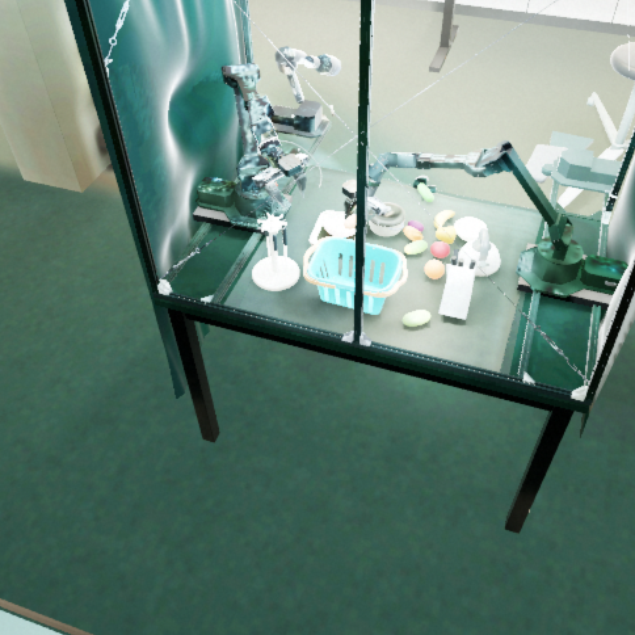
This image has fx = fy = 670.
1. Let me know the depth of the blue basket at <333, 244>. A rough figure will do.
6 ft
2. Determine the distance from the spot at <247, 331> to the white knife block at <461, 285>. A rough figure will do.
2 ft
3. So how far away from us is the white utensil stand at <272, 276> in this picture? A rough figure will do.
7 ft
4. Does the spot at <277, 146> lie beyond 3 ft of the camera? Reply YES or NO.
YES
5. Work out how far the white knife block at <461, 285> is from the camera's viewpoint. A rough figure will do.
6 ft
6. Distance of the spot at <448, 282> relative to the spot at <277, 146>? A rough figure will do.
2 ft
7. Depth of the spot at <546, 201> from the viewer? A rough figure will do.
6 ft
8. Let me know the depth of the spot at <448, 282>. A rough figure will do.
6 ft
